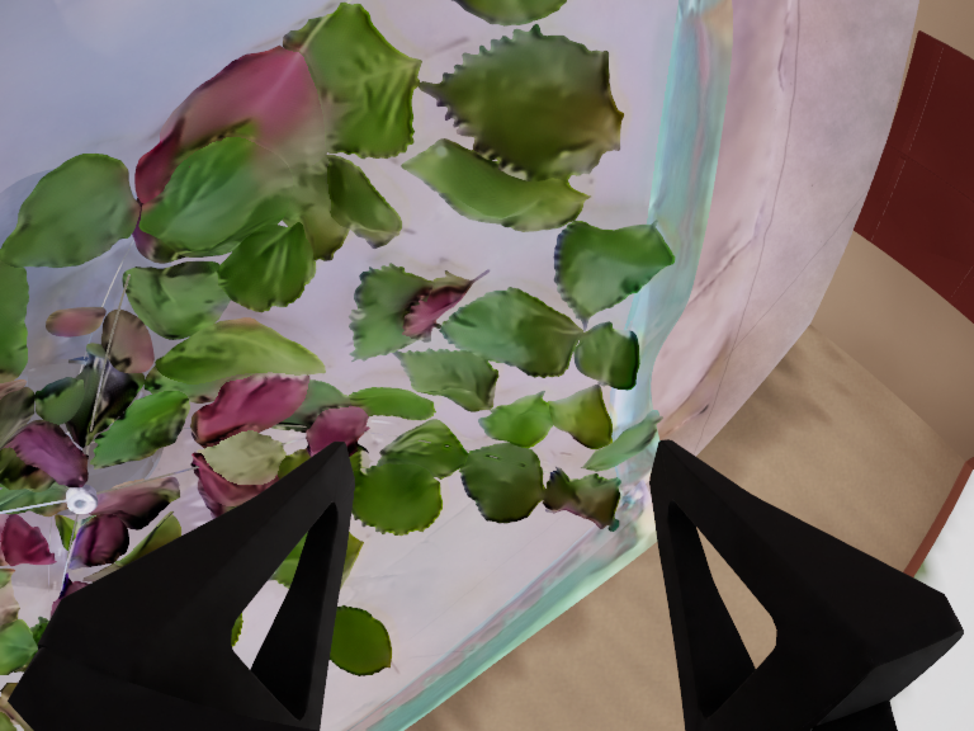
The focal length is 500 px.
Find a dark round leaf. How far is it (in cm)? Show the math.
Location: (496, 499)
Endpoints: (465, 492), (544, 473)
Apparent span = sqrt((544 - 465)^2 + (492 - 473)^2) = 81 px
True span ≈ 7.2 cm
Depth = focal length * true span / apparent span = 500 * 7.2 / 81 = 44.4 cm
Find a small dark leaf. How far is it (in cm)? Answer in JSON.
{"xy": [596, 357], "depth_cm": 32.0}
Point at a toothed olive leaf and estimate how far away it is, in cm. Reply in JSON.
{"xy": [551, 108], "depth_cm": 18.7}
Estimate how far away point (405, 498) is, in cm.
39.8
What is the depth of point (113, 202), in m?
0.14
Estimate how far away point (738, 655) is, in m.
0.08
